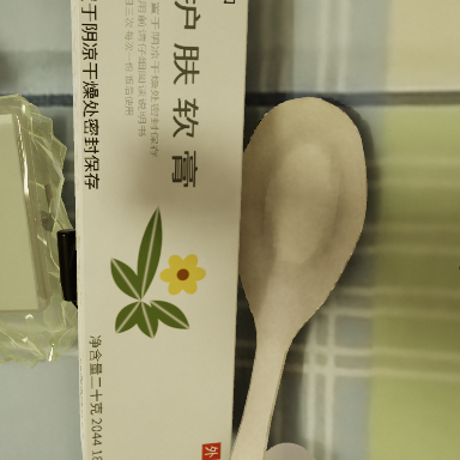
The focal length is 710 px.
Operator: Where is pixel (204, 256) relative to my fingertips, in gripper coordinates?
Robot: 0.5 cm to the right / 3.4 cm down / 6.5 cm forward
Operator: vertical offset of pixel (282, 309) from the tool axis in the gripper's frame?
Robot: 5.5 cm down
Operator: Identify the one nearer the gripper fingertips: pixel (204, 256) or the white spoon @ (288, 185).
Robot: pixel (204, 256)
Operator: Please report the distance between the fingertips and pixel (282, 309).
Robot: 9.8 cm
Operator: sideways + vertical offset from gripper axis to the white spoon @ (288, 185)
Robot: 2.7 cm to the right / 2.4 cm down
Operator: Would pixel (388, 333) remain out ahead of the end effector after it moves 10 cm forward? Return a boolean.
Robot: false
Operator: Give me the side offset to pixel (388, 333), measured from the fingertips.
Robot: 5.5 cm to the right
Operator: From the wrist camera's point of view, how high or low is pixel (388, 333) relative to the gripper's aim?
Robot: 6.2 cm down
